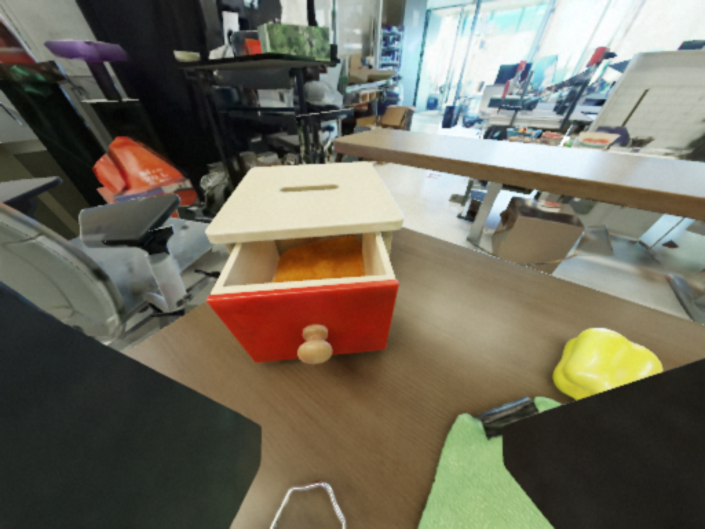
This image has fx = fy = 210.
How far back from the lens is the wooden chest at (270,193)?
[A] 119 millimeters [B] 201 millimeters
B
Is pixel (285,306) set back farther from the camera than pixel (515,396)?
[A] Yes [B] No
B
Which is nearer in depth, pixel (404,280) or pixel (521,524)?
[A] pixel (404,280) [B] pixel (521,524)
B
